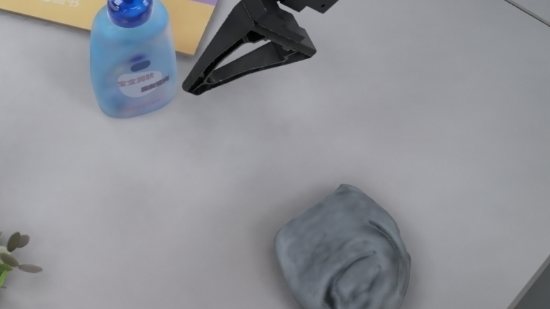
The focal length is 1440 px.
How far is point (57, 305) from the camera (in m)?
0.862
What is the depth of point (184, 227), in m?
0.888
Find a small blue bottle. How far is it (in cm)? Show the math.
Pixel: (131, 90)
Edges: (89, 63), (176, 56)
Span in pixels = √((176 - 89)² + (63 - 56)²) = 87 px
True span ≈ 5.4 cm
Depth = focal length × true span / span in pixels = 1440 × 5.4 / 87 = 89.4 cm
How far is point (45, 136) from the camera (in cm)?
92.2
